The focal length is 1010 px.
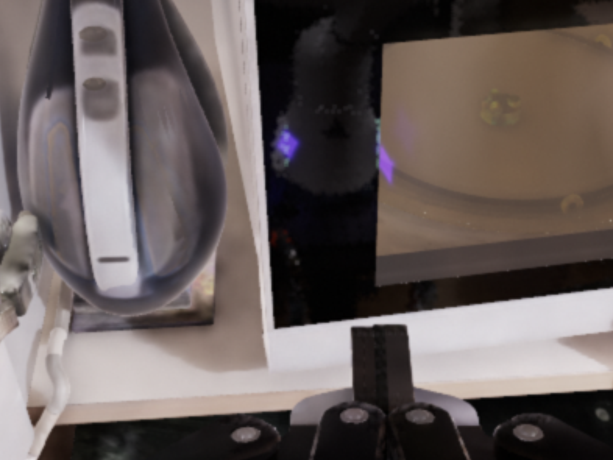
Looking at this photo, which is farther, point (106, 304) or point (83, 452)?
point (83, 452)

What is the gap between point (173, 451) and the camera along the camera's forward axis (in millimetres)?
169

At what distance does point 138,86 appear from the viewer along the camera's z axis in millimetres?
559

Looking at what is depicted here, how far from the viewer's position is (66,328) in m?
0.64

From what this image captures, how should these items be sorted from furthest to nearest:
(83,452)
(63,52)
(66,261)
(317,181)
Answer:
1. (83,452)
2. (66,261)
3. (63,52)
4. (317,181)

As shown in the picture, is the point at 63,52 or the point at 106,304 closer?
the point at 63,52

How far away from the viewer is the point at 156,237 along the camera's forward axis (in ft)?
1.89

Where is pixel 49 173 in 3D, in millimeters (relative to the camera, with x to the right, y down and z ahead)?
(-141, -31, 562)

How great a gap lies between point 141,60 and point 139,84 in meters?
0.01

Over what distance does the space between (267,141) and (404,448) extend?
1.050ft

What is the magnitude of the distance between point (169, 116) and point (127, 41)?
0.156ft

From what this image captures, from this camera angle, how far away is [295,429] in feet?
0.61

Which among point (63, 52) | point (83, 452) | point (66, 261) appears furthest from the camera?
point (83, 452)

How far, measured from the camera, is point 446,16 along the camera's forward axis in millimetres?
448

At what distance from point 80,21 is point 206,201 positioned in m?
0.12

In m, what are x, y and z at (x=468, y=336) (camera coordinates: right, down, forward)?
(0.094, 0.061, 0.580)

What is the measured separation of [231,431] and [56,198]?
413 mm

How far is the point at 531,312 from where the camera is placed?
57.5 cm

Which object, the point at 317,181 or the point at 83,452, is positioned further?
the point at 83,452

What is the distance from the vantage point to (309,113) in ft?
1.54

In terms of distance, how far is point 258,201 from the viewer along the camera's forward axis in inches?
19.61

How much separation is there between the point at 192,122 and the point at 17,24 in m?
0.14

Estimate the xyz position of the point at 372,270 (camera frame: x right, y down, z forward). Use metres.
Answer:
(0.035, 0.022, 0.540)
